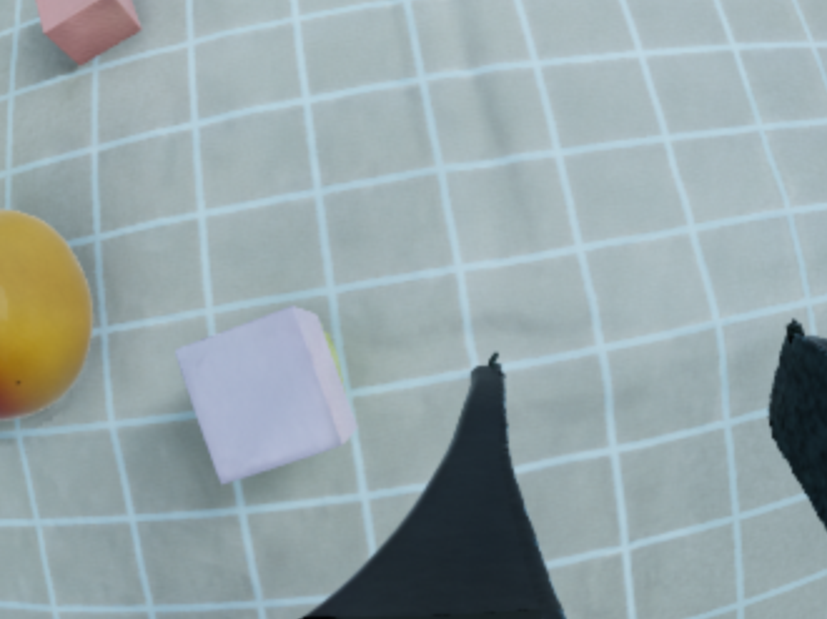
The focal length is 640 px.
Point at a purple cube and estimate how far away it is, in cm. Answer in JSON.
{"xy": [259, 414], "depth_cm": 16.1}
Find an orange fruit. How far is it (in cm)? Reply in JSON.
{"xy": [6, 279], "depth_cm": 18.0}
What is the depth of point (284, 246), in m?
0.240
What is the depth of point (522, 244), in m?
0.235
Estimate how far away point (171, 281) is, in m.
0.240
